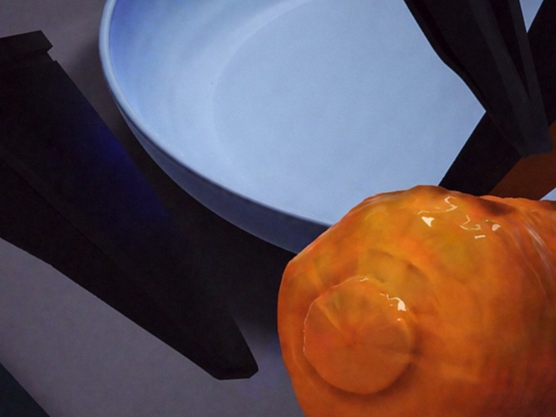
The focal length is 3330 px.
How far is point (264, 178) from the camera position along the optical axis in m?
0.853

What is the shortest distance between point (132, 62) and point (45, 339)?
0.104 meters

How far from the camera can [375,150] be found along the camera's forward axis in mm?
864

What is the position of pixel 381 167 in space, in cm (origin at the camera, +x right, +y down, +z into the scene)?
(2.7, -1.0, 85.7)

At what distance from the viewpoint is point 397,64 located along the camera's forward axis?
0.899 m

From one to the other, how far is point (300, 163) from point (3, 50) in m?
0.280

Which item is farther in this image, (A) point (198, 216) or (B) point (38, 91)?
(A) point (198, 216)

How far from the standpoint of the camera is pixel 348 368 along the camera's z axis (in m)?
0.523

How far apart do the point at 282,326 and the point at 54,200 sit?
47mm

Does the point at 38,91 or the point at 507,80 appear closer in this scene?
the point at 507,80

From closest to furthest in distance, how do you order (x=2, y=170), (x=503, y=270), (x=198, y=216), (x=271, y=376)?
1. (x=503, y=270)
2. (x=2, y=170)
3. (x=271, y=376)
4. (x=198, y=216)

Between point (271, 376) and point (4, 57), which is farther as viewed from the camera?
point (271, 376)

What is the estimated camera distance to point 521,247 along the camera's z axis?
0.529m

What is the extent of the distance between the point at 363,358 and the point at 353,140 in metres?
0.349

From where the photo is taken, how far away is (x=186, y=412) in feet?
2.562

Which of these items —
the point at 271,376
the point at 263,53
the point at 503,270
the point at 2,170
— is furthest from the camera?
the point at 263,53

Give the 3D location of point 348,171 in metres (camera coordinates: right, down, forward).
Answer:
(0.018, -0.010, 0.856)

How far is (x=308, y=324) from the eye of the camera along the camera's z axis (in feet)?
1.725

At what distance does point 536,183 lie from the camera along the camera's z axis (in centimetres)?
58.2

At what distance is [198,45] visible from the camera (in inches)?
35.56

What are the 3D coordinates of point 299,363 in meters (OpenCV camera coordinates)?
(0.003, 0.025, 0.532)

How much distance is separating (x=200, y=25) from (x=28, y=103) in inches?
13.25
